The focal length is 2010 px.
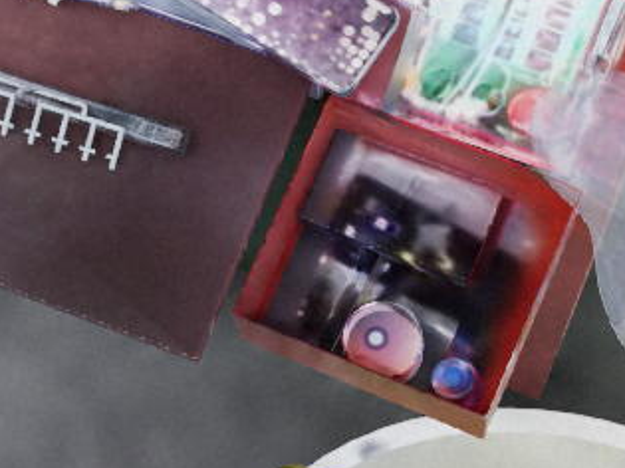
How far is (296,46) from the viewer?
1464mm

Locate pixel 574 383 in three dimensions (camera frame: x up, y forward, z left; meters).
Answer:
(-0.164, 2.202, -0.286)

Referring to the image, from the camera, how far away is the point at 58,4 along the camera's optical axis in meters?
1.493

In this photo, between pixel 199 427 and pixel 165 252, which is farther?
pixel 199 427

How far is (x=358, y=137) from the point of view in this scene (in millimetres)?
1555

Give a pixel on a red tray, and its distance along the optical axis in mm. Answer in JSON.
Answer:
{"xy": [298, 256], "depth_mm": 1555}

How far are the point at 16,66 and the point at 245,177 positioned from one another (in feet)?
0.627

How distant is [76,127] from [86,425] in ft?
2.628

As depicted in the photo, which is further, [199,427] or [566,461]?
[199,427]

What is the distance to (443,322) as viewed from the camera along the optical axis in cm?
153.6

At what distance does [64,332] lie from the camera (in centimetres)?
223.9

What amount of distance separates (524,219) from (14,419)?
0.851 m

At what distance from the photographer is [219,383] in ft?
7.271

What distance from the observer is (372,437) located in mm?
1708

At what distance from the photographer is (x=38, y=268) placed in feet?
4.719

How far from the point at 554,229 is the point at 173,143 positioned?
0.311m

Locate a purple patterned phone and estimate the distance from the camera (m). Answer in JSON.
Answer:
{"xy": [346, 40], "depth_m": 1.464}

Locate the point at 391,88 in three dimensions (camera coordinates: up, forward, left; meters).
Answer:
(0.109, 1.514, -0.060)

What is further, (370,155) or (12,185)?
(370,155)
